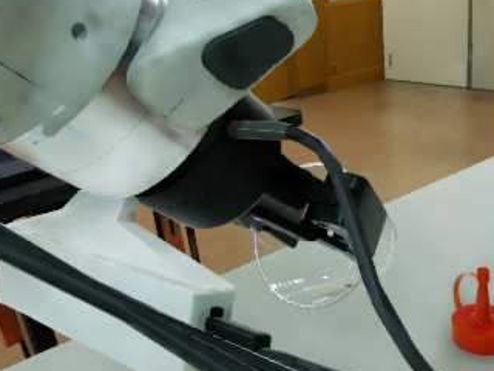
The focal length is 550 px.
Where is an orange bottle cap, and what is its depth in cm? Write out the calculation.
Position in the image: (477, 319)
Endpoints: (482, 267), (482, 355)
Size in pixels = 355 − 267 = 88 px
Actual size ≈ 5.7 cm
Depth = focal length × actual size / size in pixels = 550 × 5.7 / 88 = 35.6 cm
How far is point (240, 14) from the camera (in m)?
0.188
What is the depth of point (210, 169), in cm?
23.2
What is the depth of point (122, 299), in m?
0.087
